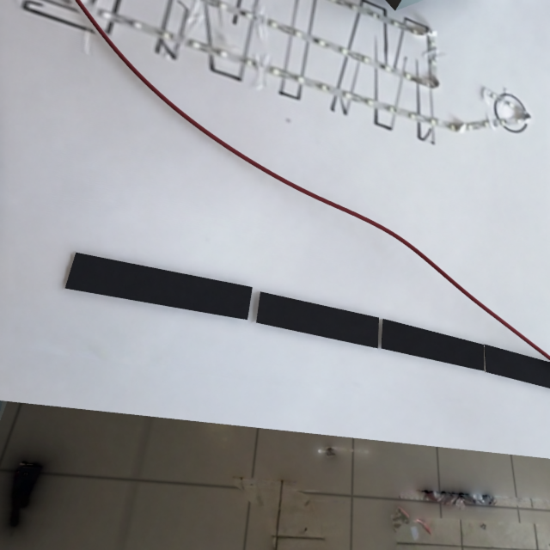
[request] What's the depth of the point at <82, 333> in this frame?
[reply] 183 mm
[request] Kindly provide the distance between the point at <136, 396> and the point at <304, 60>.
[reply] 235 mm
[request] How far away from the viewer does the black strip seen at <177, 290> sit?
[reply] 198 mm
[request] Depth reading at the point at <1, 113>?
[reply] 191 mm
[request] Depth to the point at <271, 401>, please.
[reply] 202 mm
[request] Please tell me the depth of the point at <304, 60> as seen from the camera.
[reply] 251 mm
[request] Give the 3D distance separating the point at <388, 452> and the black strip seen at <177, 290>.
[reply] 1150 mm
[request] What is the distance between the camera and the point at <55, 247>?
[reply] 186 mm
